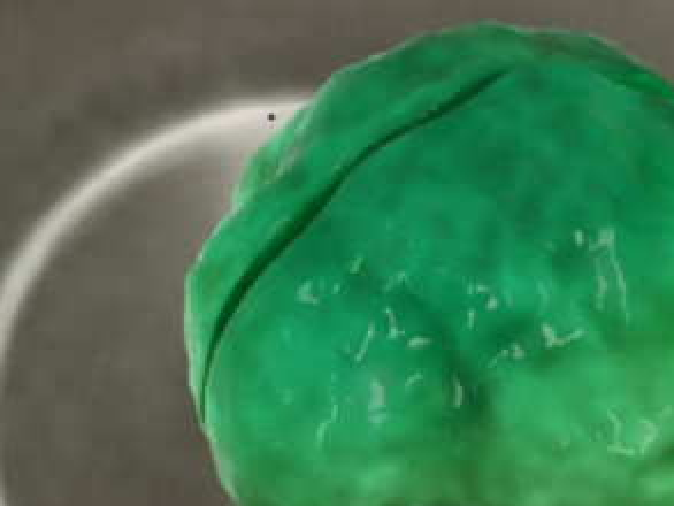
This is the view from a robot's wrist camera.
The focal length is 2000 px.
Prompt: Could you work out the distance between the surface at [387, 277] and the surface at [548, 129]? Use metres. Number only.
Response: 0.017

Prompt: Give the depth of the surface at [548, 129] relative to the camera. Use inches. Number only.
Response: 5.9

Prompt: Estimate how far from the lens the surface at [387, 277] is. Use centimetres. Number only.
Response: 14.5

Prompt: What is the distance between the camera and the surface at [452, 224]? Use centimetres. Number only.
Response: 14.5

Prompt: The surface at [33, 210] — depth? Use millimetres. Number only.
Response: 253

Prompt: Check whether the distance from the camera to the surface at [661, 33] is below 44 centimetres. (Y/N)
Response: Y.

